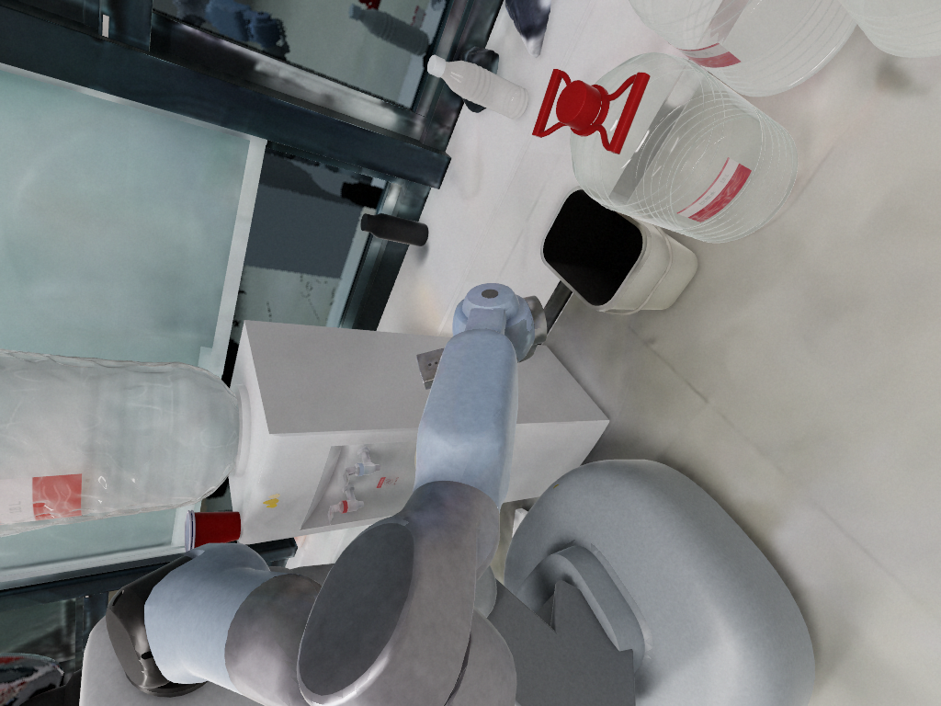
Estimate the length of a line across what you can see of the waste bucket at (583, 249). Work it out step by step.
True size: about 33.5 cm
Edges: (547, 228), (679, 294)
Apparent size = sqrt((679 - 547)^2 + (294 - 228)^2) = 148 px
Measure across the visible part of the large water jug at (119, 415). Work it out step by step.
True size: about 24.8 cm
Edges: (119, 360), (119, 515)
Apparent size = 515 - 360 = 155 px
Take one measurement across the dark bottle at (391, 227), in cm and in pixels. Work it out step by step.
True size: about 17.8 cm
Edges: (361, 222), (428, 235)
Apparent size = sqrt((428 - 361)^2 + (235 - 222)^2) = 68 px
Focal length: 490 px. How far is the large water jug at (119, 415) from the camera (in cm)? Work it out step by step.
Distance from the camera = focal length * true size / apparent size = 490 * 24.8 / 155 = 78.4 cm
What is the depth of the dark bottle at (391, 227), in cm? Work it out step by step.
Distance from the camera = focal length * true size / apparent size = 490 * 17.8 / 68 = 128.3 cm
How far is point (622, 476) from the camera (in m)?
0.951
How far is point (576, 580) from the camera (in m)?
0.884
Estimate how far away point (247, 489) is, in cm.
86.8
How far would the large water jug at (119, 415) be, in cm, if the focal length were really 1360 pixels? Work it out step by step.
Distance from the camera = focal length * true size / apparent size = 1360 * 24.8 / 155 = 217.6 cm
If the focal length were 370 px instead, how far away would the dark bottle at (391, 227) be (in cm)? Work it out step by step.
Distance from the camera = focal length * true size / apparent size = 370 * 17.8 / 68 = 96.9 cm
